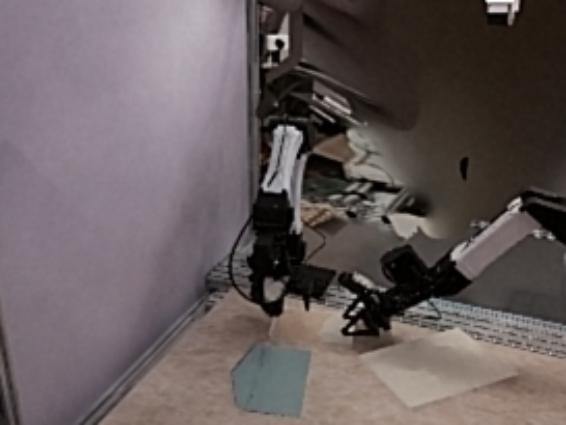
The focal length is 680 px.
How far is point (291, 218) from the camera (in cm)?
146.4
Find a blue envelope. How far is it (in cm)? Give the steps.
Location: (264, 374)
Opposite edges: (232, 375), (306, 384)
Size in pixels = √((306 − 232)² + (384 − 375)²) = 75 px
Real size ≈ 15.1 cm
Distance = focal length × real size / size in pixels = 680 × 15.1 / 75 = 136.9 cm
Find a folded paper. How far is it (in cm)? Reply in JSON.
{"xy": [436, 376], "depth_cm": 138.6}
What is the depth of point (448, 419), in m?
1.27
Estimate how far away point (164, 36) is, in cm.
146.1
